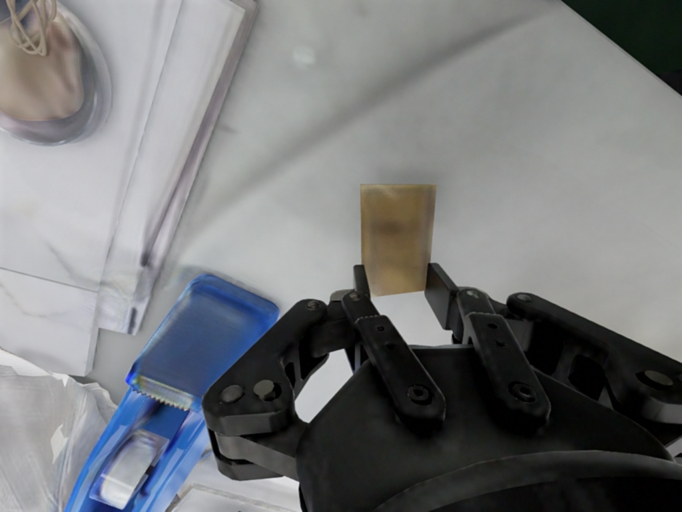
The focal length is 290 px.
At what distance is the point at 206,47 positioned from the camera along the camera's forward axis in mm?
162

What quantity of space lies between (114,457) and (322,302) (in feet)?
0.652

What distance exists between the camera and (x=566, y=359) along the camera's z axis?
0.328 feet

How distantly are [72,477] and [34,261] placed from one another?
177mm

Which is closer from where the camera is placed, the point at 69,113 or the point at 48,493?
the point at 69,113

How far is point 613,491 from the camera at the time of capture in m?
0.031

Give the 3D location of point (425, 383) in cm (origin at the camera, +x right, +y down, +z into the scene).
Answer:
(2.1, 3.2, 7.1)

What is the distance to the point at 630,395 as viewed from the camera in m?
0.075

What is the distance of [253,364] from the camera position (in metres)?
0.086

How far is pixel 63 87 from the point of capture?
15.8 cm

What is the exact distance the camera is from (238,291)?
0.223m

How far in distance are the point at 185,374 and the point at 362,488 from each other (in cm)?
14.2

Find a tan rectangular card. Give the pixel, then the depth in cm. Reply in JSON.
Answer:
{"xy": [400, 251], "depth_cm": 16.0}

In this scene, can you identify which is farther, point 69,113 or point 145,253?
point 145,253

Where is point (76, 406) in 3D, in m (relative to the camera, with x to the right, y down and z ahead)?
(-0.225, 0.128, 0.243)

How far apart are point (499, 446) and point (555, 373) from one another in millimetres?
61

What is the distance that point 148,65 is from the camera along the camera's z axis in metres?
0.165

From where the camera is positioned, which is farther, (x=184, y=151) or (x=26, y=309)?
(x=26, y=309)
